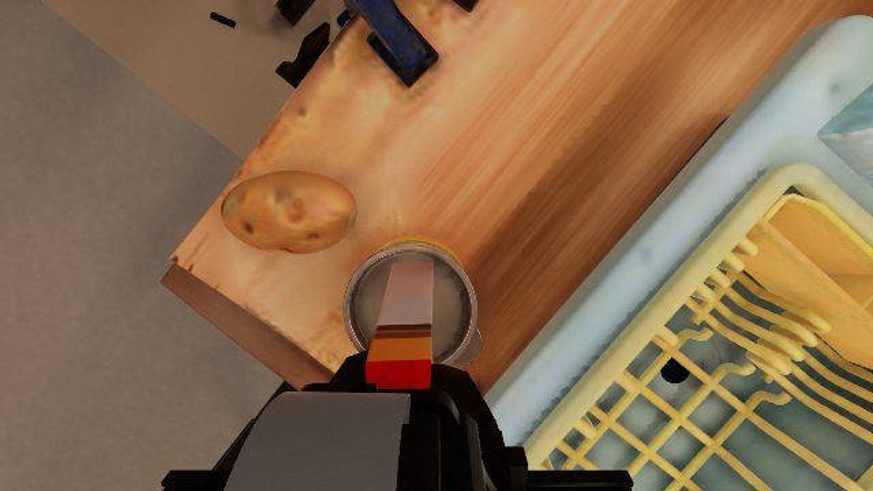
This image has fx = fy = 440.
Operator: need to line up on the yellow dish rack at (825, 231), how much each way
(a) 162 millimeters left / 36 millimeters up (b) 162 millimeters right / 36 millimeters up (c) 162 millimeters right / 36 millimeters down (d) 162 millimeters left / 36 millimeters down
Robot: b
Operator: Looking down the gripper's axis, how far ahead of the tips is the yellow dish rack at (825, 231)?
(a) 107 millimeters (b) 50 millimeters
Robot: b
